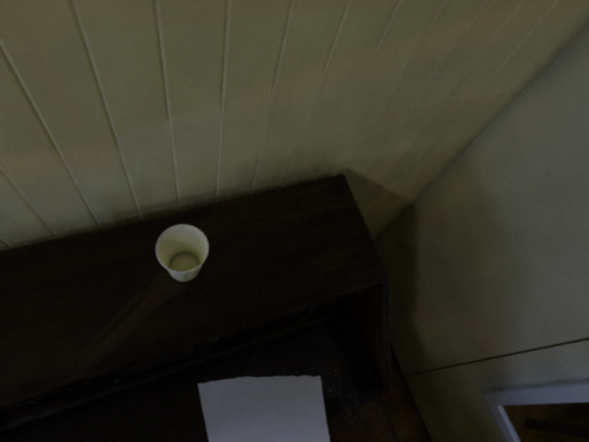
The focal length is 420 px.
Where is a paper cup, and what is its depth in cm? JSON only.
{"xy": [183, 258], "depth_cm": 83.8}
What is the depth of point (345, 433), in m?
1.01
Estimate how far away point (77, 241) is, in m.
0.82
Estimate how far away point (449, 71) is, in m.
0.81
